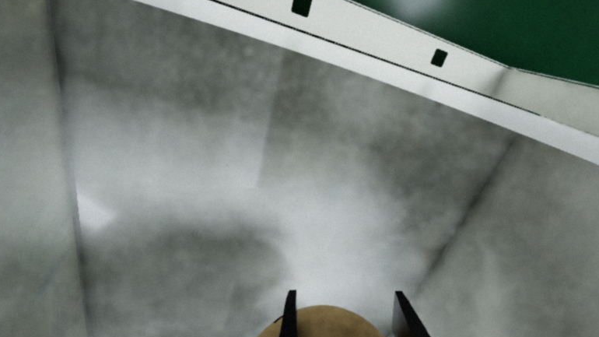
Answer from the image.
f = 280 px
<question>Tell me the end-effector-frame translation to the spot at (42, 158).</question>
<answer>13.2 centimetres to the left; 6.2 centimetres up; 2.0 centimetres forward.</answer>
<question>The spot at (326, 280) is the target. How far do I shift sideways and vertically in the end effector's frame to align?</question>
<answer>1.1 centimetres to the left; 6.4 centimetres down.</answer>
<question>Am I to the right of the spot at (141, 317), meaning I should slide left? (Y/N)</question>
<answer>Y.</answer>
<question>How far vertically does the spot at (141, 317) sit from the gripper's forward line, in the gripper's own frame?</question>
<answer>7.1 centimetres down.</answer>
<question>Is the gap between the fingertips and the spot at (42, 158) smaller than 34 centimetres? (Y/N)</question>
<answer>Y.</answer>
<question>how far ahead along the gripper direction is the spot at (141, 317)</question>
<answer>6.3 centimetres.</answer>
